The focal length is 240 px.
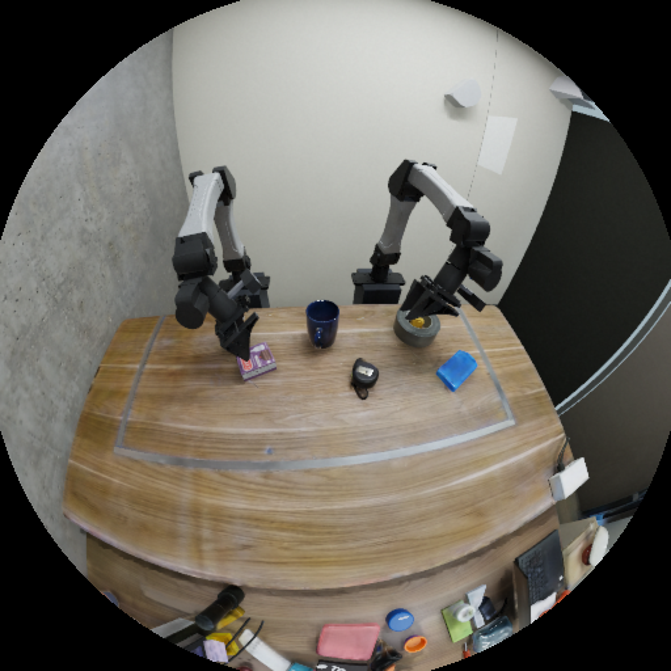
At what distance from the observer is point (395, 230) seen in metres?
0.651

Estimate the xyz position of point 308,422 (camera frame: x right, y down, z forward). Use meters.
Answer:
(-0.058, 0.189, 0.497)

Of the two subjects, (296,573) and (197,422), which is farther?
(197,422)

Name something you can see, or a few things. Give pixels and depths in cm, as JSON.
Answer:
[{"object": "white power outlet box", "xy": [558, 485], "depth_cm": 32.5}, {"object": "dark blue cup", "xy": [324, 336], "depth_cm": 58.4}, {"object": "blue block", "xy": [456, 378], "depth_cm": 56.0}, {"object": "purple package", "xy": [264, 354], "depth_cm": 57.0}]

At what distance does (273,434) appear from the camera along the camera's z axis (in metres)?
0.472

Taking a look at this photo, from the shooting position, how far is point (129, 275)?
0.693 meters

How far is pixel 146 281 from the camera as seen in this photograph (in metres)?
0.814

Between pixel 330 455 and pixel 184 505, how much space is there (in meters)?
0.340

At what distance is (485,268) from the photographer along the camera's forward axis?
15.08 inches

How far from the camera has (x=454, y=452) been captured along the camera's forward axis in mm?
451

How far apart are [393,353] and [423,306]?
0.187 meters

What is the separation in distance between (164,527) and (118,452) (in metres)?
0.230

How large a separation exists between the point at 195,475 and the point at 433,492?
498 mm

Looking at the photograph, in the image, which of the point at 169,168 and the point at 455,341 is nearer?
the point at 455,341

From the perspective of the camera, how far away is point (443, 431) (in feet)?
1.596

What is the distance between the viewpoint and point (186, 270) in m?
0.377

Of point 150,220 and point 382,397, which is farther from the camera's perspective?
point 150,220

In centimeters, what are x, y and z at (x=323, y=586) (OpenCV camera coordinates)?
(-2.3, 45.6, 26.4)
